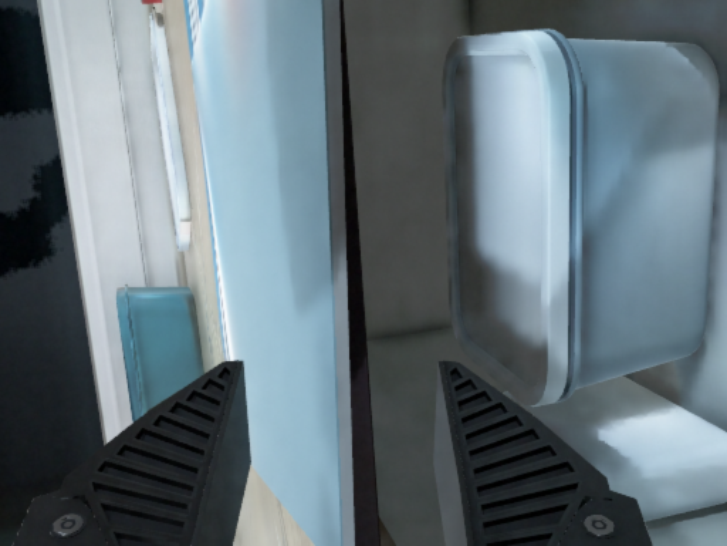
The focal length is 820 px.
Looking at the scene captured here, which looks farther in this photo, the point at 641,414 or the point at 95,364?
the point at 95,364

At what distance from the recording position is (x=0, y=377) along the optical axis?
805mm

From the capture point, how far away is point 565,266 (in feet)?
0.92

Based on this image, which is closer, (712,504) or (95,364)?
(712,504)

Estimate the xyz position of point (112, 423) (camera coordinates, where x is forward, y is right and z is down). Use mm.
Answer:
(827, -252, 151)

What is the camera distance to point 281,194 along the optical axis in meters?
0.20

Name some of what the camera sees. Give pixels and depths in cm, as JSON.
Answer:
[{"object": "lidded blue tub", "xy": [626, 105], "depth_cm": 27.7}]

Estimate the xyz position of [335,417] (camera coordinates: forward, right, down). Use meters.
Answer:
(0.174, -0.006, 0.030)

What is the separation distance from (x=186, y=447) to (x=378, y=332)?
0.36 metres

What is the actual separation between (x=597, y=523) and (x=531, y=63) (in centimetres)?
18.4

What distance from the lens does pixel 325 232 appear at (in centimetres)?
16.2

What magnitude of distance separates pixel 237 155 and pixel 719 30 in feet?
0.57

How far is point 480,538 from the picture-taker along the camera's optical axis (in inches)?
5.09

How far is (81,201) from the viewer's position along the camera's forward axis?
77.5cm

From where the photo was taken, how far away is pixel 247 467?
0.18m

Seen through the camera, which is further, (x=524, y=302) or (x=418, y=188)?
(x=418, y=188)

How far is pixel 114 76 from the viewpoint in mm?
755

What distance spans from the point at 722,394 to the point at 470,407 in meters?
0.19
